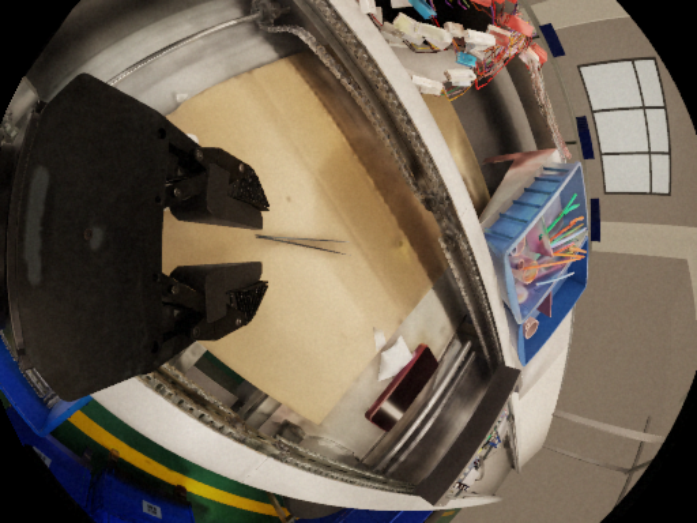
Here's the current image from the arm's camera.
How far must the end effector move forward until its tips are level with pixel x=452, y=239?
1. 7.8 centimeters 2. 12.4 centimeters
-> 2
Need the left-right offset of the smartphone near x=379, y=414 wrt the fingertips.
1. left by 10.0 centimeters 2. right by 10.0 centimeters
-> 2
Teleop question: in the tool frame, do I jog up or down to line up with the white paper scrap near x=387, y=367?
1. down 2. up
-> 1
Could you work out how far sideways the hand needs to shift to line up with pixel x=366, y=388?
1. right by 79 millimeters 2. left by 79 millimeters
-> 1
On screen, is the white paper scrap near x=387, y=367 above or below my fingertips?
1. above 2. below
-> 2
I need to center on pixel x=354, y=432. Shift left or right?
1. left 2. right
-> 2
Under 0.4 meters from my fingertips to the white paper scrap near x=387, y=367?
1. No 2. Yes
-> 2
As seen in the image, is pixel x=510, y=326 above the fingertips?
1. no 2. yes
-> 1
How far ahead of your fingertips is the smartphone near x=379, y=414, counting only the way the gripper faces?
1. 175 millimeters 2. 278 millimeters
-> 1
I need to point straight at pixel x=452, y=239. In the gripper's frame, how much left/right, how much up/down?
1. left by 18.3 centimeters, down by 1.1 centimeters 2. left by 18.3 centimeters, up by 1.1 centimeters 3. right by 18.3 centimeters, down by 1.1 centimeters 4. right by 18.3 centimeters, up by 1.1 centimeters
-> 4
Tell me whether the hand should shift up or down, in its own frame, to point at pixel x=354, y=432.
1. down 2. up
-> 1
